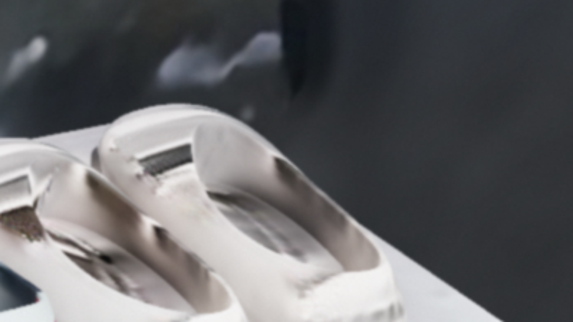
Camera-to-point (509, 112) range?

5.7 ft

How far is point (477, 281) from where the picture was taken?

6.0 ft

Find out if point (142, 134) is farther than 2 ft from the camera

yes

